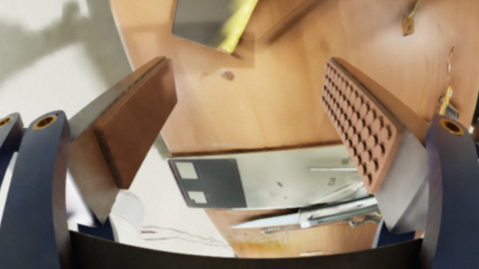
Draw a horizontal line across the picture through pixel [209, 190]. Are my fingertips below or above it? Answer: above
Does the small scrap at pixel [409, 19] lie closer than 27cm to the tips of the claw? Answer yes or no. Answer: yes
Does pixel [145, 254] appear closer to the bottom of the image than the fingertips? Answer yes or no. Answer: yes
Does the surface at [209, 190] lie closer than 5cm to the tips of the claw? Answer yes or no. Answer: no
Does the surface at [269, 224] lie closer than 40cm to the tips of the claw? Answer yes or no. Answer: yes
